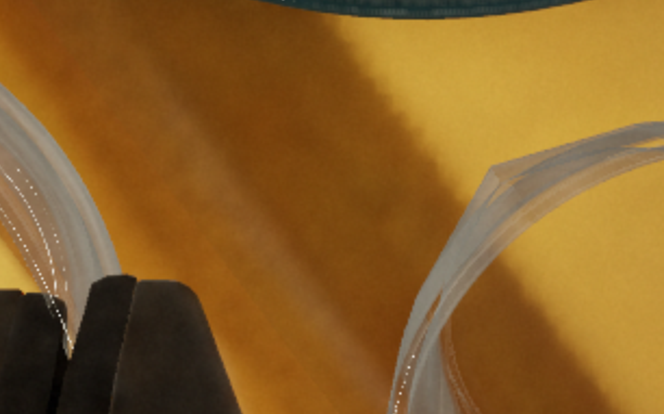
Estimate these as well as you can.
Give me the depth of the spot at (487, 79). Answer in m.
0.278 m

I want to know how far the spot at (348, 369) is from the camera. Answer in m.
0.284 m

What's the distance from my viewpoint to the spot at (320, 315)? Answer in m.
0.283 m

